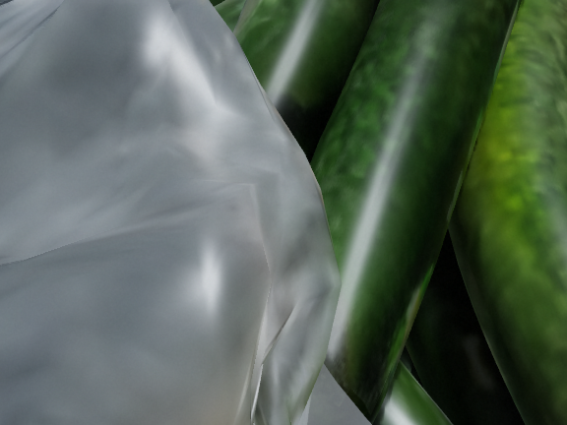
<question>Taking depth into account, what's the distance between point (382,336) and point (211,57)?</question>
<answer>Best guess: 7.3 centimetres.</answer>
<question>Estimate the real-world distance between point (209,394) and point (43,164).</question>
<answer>The distance is about 7.7 centimetres.</answer>
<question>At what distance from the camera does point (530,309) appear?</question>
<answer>43.8 centimetres from the camera.</answer>
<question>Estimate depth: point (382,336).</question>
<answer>Estimated at 41.4 centimetres.</answer>
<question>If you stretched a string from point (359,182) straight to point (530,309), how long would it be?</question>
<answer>It's about 5.1 centimetres.</answer>
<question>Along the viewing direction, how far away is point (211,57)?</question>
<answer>It's about 41.1 centimetres away.</answer>
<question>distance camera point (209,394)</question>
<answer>Roughly 34.5 centimetres.</answer>
